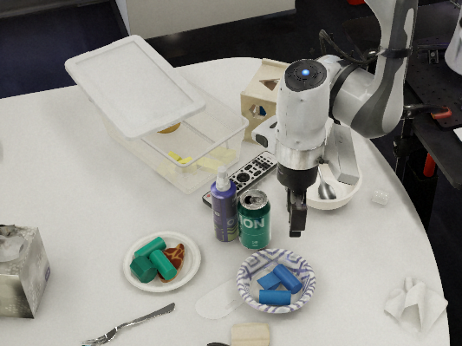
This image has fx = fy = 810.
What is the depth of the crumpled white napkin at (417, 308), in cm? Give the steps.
Real size: about 9.9 cm
Opposite edges: (393, 289), (434, 321)
Size in the image = sqrt((434 - 393)^2 + (321 - 289)^2) = 52 px
Distance = focal length * real size / size in the image = 810 * 9.9 / 52 = 154.2 cm
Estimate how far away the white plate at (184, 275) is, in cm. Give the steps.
Real size: about 15.2 cm
Opposite edges: (124, 274), (198, 249)
Size in the image = sqrt((198 - 124)^2 + (274 - 249)^2) = 78 px
Distance = focal length * real size / size in the image = 810 * 15.2 / 78 = 157.8 cm
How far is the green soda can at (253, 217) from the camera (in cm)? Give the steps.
Real size: about 12.6 cm
Opposite edges: (253, 189), (253, 249)
Size in the image = 249 - 189 = 60 px
Distance = focal length * real size / size in the image = 810 * 12.6 / 60 = 170.1 cm
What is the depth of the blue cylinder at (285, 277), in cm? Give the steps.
Real size: about 6.6 cm
Opposite edges: (275, 267), (299, 291)
Size in the image = sqrt((299 - 275)^2 + (291 - 267)^2) = 34 px
Distance = focal length * real size / size in the image = 810 * 6.6 / 34 = 157.2 cm
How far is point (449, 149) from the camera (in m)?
1.63
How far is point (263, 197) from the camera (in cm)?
157.6
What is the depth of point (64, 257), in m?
1.62
